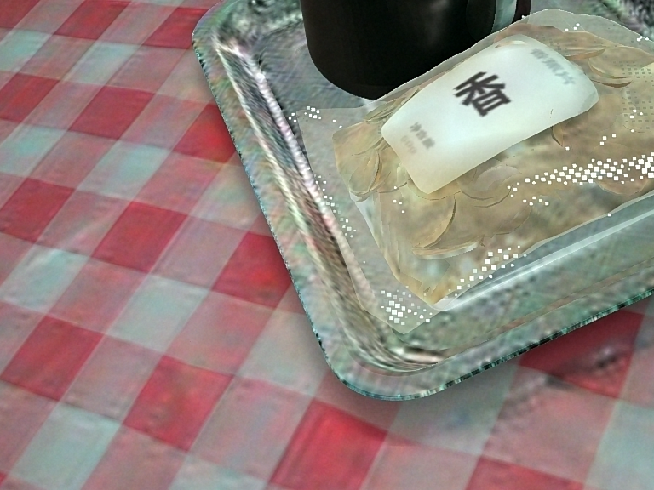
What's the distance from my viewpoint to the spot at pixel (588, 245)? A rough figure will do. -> 35 centimetres
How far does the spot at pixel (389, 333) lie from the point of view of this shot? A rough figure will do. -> 35 centimetres
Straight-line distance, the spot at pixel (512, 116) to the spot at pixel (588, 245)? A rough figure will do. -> 5 centimetres
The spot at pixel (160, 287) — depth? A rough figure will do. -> 40 centimetres
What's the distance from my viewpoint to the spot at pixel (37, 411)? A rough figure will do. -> 37 centimetres
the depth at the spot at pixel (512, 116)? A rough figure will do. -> 35 centimetres
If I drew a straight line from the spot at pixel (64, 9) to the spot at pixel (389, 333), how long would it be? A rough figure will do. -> 31 centimetres
